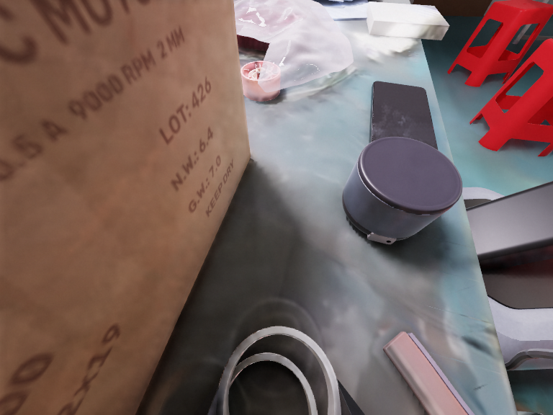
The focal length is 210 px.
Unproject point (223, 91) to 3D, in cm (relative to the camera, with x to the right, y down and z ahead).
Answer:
(-3.5, -7.7, 13.5)

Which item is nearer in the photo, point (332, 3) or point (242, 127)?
point (242, 127)

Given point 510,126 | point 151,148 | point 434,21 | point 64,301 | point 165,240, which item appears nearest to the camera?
point 64,301

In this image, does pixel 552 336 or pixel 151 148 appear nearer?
pixel 151 148

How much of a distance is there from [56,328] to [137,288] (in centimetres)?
3.2

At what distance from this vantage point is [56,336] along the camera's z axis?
0.064 metres

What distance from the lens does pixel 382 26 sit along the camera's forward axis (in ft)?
1.314

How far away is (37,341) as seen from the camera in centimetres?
5.9

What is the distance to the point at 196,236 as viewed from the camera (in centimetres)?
14.1

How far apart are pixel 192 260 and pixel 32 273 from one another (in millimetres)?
92

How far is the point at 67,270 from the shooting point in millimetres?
62

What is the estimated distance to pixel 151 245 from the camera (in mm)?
98

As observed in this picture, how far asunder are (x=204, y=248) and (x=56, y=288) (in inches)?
3.89

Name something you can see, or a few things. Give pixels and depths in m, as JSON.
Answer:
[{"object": "pink box cutter", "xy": [438, 386], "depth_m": 0.123}, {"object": "grey ring", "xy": [324, 365], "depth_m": 0.100}]

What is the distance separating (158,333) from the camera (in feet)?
0.399

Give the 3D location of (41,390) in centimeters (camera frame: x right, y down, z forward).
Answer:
(-7.2, 5.6, 6.3)

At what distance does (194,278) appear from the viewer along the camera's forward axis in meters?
0.153

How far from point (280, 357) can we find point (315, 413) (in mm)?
31
